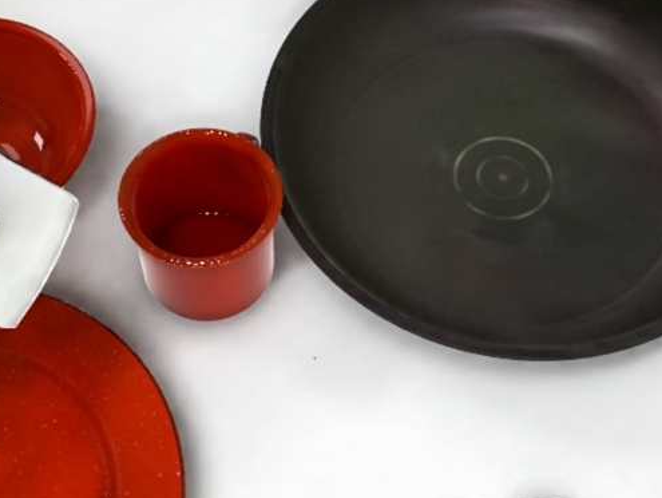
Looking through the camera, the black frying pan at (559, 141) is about 78 cm away.
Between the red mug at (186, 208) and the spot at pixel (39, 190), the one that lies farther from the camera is the red mug at (186, 208).
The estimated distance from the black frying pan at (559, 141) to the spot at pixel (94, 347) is 33 cm.
